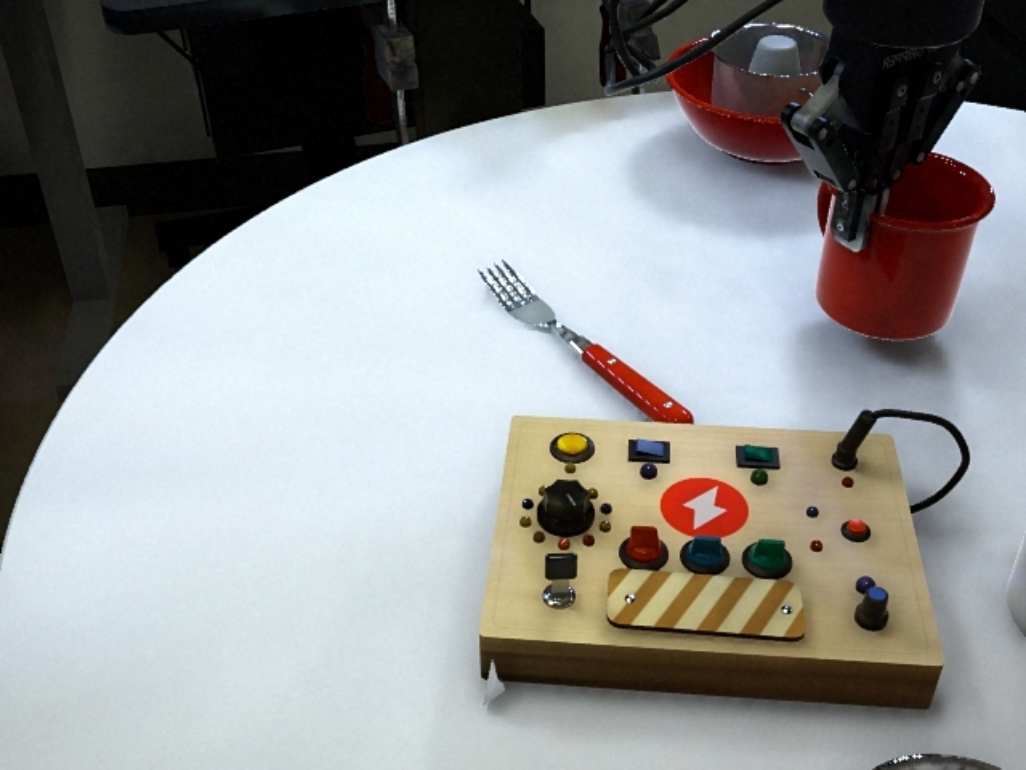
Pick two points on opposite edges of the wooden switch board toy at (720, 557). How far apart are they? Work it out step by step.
Real size ≈ 19.5 cm
Edge pixels: (490, 555), (921, 559)
Apparent size = √((921 − 490)² + (559 − 555)²) = 431 px
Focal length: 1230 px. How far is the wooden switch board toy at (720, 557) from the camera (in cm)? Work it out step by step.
Depth = focal length × real size / apparent size = 1230 × 19.5 / 431 = 55.6 cm
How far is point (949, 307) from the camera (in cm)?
70.3
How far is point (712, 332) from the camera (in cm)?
74.6
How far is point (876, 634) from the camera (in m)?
0.521
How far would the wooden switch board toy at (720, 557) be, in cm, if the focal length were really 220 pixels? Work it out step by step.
Depth = focal length × real size / apparent size = 220 × 19.5 / 431 = 10.0 cm
